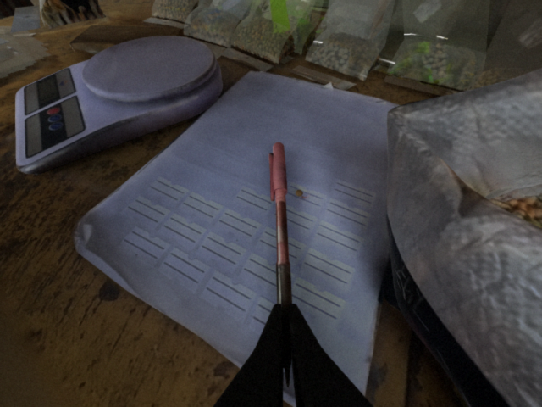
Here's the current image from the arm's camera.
What's the camera's distance to the white digital scale at (x=80, y=92)? Reply in plain English. Answer: I'd estimate 23.0cm.
How far away does the clear plastic seed bag at (x=356, y=26) sit from the point where this was shot? Reply in plain English. Answer: It's about 30.6cm away.
What distance is pixel (x=396, y=373) from the camera at? Reply in plain English. Answer: Somewhere near 11.8cm.
